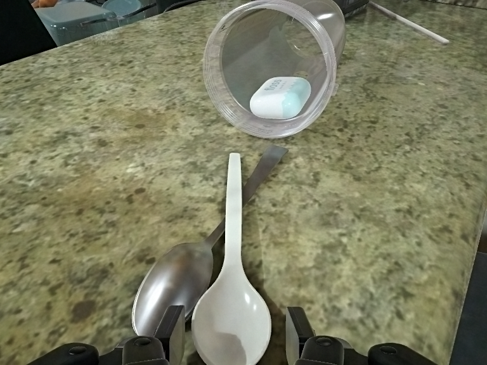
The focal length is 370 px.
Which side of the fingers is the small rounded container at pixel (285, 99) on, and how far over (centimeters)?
From here, 3.7 cm right.
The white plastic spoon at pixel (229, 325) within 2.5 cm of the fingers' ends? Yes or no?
Yes
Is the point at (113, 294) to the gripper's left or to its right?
I'd say left.
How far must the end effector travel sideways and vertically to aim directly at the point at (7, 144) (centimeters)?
You'd go 18.5 cm left and 9.6 cm up.
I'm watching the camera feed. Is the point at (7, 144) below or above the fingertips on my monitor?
The point at (7, 144) appears above the fingertips in the image.
